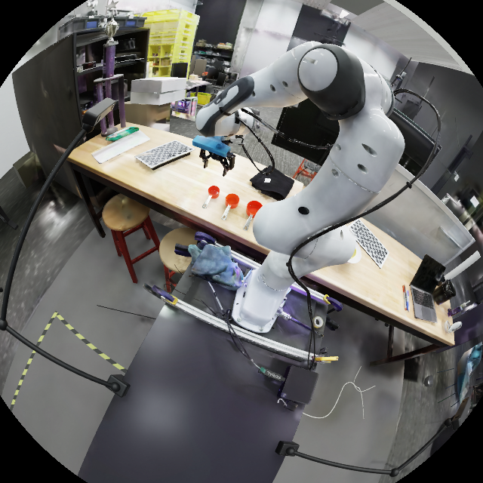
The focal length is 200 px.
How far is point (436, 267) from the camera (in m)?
0.803
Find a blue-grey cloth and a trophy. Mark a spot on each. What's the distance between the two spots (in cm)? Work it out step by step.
Blue-grey cloth: pixel (220, 259), depth: about 67.2 cm
Trophy: pixel (108, 75), depth: about 72.9 cm
Difference across the image: about 136.3 cm
Depth difference = 72.9 - 67.2 = 5.7 cm
Total distance = sqrt(difference across the image^2 + depth difference^2) = sqrt(136.3^2 + 5.7^2) = 136.4 cm
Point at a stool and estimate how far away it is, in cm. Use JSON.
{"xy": [129, 217], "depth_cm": 107.9}
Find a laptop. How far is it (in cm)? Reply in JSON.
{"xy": [426, 282], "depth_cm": 83.9}
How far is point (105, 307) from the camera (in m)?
1.255
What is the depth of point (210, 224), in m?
0.803
